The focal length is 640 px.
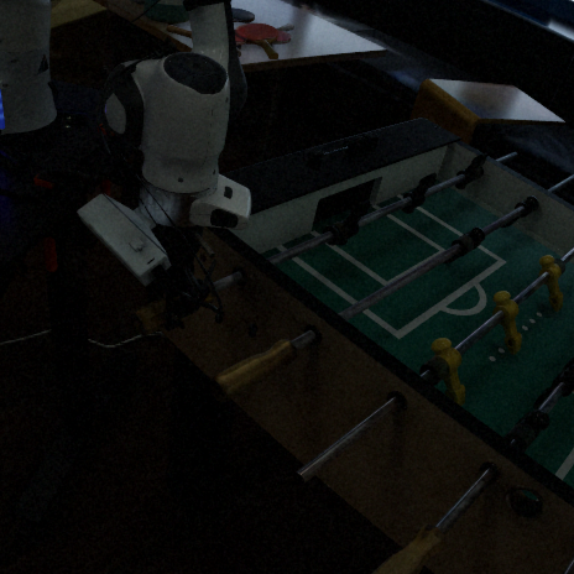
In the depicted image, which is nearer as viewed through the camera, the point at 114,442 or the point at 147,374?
the point at 114,442

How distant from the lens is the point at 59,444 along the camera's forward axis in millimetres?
1503

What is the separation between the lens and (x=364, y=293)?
1.07 metres

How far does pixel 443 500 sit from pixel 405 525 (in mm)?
106

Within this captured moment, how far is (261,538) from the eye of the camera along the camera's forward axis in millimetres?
1471

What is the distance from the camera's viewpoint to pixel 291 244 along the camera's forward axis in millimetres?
1149

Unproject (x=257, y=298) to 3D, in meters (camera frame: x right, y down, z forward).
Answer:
(-0.042, 0.017, 0.923)

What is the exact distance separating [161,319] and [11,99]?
48.7 cm

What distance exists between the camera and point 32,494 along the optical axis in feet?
4.52

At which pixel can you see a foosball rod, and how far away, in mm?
(465, 243), 1090 mm

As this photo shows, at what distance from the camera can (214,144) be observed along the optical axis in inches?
25.77

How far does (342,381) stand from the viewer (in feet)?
2.81

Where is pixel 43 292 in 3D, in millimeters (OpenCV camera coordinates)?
(-803, 22, 2000)

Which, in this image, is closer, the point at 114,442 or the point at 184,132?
the point at 184,132

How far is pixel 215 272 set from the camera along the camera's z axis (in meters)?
0.98

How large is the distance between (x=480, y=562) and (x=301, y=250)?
1.775ft

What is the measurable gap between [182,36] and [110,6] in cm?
43.2

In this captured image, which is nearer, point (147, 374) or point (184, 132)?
point (184, 132)
